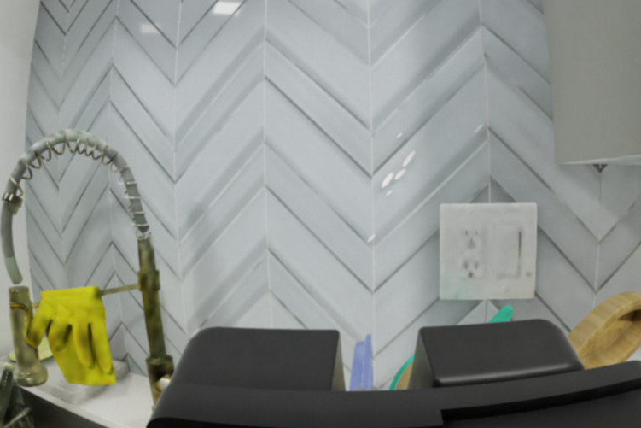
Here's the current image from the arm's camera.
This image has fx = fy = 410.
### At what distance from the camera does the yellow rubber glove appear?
40.1 cm

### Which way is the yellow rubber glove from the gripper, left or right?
left

